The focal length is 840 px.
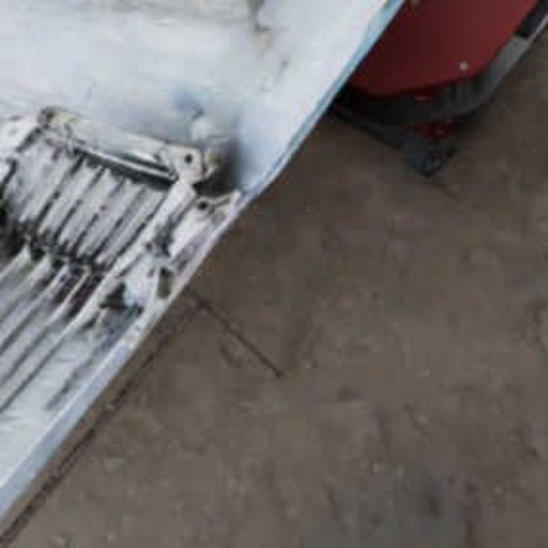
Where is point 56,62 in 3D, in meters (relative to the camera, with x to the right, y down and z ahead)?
(-0.280, -0.273, 1.070)

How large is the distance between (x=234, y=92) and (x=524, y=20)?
569 mm

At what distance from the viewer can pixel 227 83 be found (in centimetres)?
96.8

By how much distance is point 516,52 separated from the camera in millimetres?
1357

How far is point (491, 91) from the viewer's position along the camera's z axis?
1.338 metres

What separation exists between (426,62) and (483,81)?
5.15 inches

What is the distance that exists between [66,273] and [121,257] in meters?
0.071

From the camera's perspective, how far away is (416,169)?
147.0 centimetres

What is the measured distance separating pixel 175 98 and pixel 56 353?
32.7 cm

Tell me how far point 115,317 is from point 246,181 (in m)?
0.201

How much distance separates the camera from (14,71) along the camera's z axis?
108.9 centimetres

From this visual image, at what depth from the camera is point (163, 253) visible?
2.938 feet

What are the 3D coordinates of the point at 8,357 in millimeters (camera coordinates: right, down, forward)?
(-282, 88, 906)

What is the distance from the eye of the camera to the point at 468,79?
4.181 ft

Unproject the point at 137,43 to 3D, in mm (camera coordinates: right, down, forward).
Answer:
(-171, -288, 1033)

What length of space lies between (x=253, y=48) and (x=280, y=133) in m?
0.123

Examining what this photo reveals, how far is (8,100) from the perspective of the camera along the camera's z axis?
1.077 m

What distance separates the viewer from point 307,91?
2.964 feet
